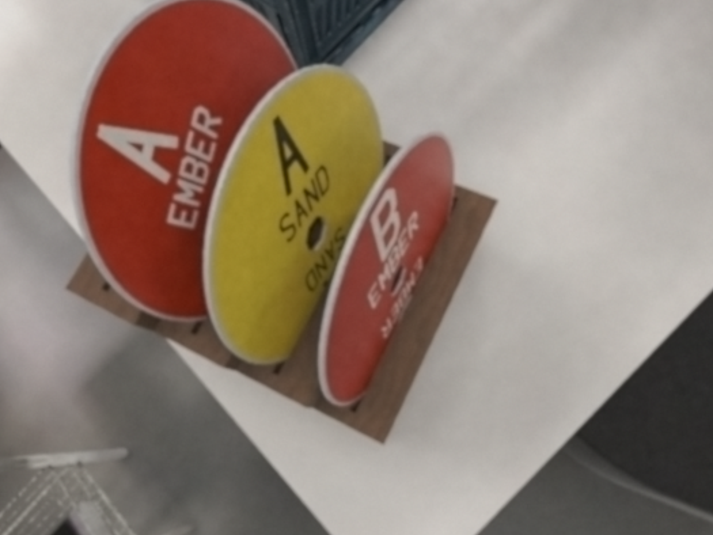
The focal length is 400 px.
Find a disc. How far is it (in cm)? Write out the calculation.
Position in the image: (256, 312)
Opposite edges: (219, 335), (350, 73)
Apparent span = sqrt((350 - 219)**2 + (335 - 73)**2) = 293 px
Real span ~ 10.6 cm
Depth = focal length * real span / apparent span = 400 * 10.6 / 293 = 14.5 cm
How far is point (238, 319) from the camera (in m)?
0.145
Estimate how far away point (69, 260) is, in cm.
114.5
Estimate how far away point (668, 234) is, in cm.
24.4
